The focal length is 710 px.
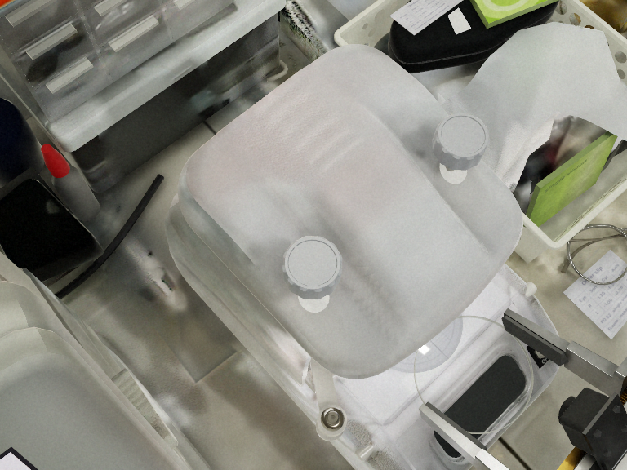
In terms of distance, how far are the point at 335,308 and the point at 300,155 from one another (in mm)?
86

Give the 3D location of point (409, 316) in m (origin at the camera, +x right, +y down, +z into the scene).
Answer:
(0.052, 0.044, 0.380)

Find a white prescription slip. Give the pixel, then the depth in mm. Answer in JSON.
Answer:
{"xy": [583, 293], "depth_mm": 621}

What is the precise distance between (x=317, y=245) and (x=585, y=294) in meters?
0.367

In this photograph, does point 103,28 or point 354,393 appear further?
point 103,28

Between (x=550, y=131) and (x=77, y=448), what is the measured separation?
1.680ft

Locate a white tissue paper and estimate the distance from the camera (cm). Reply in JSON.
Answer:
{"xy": [580, 73], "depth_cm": 59.3}

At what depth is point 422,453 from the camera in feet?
1.518

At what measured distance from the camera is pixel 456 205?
41.2 centimetres

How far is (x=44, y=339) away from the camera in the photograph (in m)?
0.164

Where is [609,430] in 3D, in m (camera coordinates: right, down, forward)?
(0.145, 0.096, 0.346)

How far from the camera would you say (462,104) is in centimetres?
58.7

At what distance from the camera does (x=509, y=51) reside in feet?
1.962

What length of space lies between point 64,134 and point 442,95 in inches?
12.56

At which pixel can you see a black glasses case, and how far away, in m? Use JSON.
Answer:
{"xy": [420, 58], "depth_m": 0.594}

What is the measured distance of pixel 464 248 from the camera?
0.392 m

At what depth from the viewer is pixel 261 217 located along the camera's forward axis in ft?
1.246

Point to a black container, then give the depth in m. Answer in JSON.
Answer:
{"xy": [46, 253], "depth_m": 0.557}

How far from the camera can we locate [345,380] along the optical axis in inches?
18.17

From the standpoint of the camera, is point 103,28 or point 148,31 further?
point 148,31

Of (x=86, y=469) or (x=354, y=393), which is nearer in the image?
(x=86, y=469)
